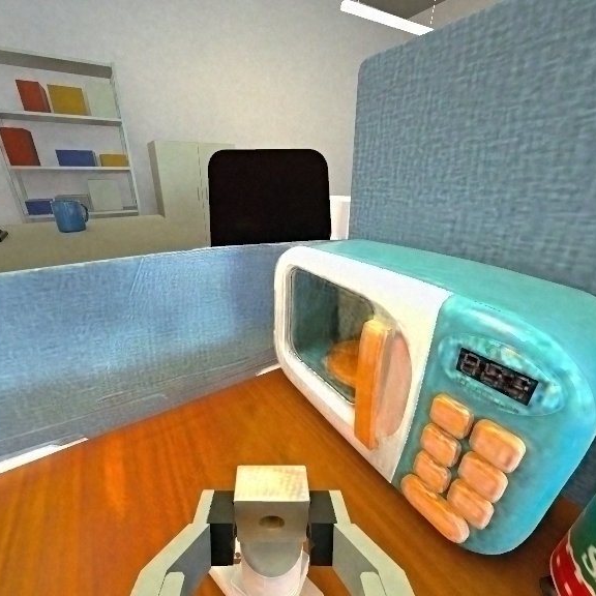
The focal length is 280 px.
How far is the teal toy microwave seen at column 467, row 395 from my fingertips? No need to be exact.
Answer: 11 centimetres
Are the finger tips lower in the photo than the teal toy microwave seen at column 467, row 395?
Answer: yes
